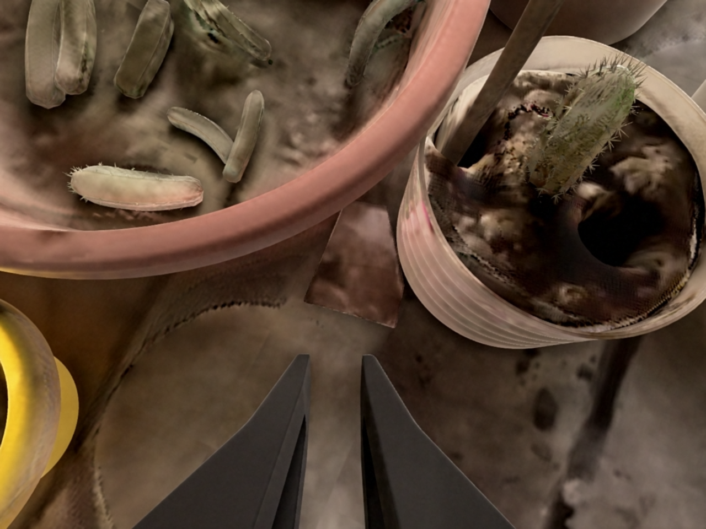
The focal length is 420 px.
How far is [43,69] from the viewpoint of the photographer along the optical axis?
11.5cm

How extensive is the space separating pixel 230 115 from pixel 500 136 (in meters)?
0.082

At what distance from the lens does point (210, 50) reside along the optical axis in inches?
5.16

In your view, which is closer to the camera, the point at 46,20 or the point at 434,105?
the point at 434,105

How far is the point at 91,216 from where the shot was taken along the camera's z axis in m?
0.114

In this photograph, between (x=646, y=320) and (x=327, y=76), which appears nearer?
(x=646, y=320)

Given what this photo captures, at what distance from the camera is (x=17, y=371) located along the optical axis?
0.358 ft

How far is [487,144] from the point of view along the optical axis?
0.129 meters

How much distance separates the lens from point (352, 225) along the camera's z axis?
16.7 cm

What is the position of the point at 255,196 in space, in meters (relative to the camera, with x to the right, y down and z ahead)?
(-0.029, -0.020, 0.123)

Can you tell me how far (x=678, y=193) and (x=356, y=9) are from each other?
11.4 cm

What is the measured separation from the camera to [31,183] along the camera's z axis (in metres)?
0.116

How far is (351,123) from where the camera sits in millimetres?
131

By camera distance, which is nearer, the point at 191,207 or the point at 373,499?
the point at 373,499

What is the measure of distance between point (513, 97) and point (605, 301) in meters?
0.065

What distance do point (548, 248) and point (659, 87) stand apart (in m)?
0.058

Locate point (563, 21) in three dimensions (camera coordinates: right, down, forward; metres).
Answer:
(0.089, -0.103, 0.176)

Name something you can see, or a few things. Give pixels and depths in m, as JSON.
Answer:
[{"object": "small pot", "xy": [512, 184], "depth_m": 0.121}, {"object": "thin stick", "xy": [507, 71], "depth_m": 0.082}, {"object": "pink shard", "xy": [343, 276], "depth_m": 0.161}]
